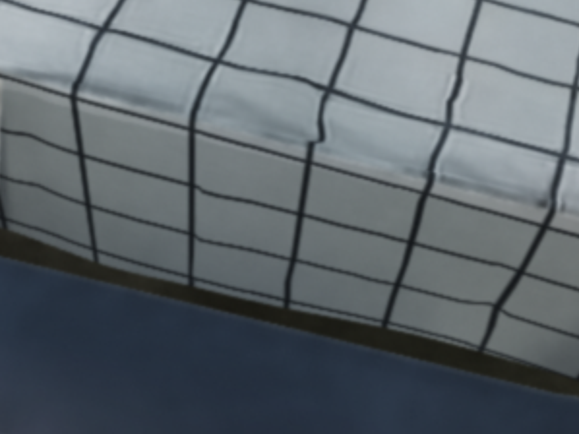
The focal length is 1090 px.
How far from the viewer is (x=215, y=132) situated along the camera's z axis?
1.390 feet

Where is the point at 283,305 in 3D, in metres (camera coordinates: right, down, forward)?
(-0.003, 0.042, 0.522)

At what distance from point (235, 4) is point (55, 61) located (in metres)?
0.08

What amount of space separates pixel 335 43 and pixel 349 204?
6.7 cm

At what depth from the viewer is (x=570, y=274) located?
0.44 m

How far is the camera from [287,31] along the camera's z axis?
0.45 meters

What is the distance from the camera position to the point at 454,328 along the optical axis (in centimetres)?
50.7

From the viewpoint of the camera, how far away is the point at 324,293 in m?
0.51

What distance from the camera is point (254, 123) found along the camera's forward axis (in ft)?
1.38

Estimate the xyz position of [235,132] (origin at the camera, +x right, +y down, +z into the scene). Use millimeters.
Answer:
(-21, -33, 421)

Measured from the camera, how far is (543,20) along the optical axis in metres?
0.47

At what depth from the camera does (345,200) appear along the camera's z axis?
438 millimetres

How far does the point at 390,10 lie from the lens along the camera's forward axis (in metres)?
0.46

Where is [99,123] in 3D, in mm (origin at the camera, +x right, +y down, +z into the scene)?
(-76, -38, 435)

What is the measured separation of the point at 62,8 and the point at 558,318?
0.25m
